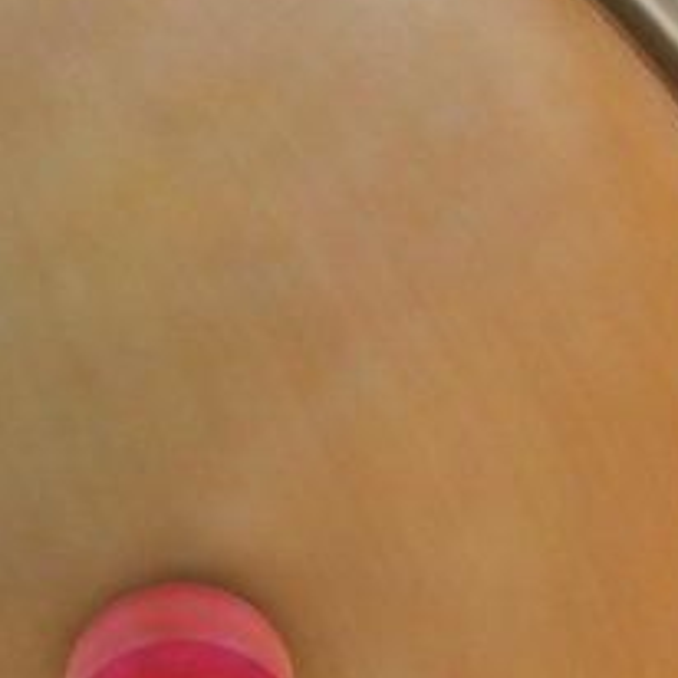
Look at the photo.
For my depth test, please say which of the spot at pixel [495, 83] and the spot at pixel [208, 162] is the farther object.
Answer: The spot at pixel [495, 83], it's more distant.
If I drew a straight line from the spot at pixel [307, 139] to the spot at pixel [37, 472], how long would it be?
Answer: Roughly 178mm.
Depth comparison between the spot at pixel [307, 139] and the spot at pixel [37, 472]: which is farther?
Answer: The spot at pixel [307, 139], by depth.
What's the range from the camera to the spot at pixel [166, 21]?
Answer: Its depth is about 286mm.
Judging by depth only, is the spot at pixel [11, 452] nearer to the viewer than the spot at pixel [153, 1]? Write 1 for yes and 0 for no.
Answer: 1
